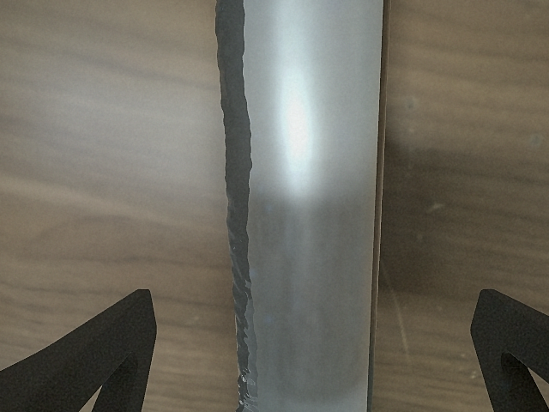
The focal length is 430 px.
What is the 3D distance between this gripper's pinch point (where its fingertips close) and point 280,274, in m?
0.01

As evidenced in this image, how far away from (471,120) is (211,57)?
0.09 metres

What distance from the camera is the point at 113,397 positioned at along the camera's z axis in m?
0.09

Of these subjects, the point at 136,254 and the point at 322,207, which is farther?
the point at 136,254

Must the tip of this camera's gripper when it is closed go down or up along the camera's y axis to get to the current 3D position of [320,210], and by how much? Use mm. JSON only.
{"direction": "up", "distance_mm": 24}

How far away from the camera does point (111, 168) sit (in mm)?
153

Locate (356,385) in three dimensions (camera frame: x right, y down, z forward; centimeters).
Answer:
(2.4, 5.4, 12.9)

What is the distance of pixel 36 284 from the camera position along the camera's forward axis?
167mm

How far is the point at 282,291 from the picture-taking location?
11.6 centimetres

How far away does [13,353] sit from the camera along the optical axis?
175mm

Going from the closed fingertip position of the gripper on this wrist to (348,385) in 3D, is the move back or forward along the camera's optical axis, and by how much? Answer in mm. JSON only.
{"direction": "forward", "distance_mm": 19}

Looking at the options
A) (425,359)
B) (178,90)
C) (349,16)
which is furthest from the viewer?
(425,359)

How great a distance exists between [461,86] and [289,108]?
7.3 cm

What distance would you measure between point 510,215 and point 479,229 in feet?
0.04

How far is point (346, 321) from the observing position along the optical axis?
12.0 centimetres

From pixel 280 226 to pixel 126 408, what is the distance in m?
0.05

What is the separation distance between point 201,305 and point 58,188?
67 mm

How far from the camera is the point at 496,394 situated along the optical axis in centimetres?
9.6

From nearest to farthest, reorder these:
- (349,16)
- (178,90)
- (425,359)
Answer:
(349,16) < (178,90) < (425,359)

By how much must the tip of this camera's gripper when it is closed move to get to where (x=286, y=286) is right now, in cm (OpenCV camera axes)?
(-0.7, -0.4, 0.7)

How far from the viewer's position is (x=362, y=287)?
121 millimetres

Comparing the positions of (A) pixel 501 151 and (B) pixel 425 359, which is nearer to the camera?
(A) pixel 501 151

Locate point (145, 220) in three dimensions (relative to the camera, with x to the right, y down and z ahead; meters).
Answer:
(-0.047, 0.005, 0.158)

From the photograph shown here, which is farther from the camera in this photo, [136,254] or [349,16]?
[136,254]

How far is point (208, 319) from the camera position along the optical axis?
6.66 inches

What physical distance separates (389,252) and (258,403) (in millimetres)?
70

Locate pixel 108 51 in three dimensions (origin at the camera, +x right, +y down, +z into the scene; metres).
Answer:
(-0.054, -0.051, 0.143)
